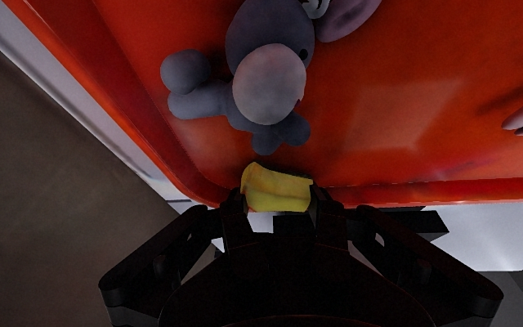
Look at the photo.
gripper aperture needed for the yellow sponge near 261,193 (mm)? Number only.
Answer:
38
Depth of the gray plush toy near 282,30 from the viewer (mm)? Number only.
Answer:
52
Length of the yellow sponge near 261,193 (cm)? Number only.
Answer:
5.6
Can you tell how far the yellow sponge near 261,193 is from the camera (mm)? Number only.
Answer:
130
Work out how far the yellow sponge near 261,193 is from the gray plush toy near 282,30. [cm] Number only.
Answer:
9.8
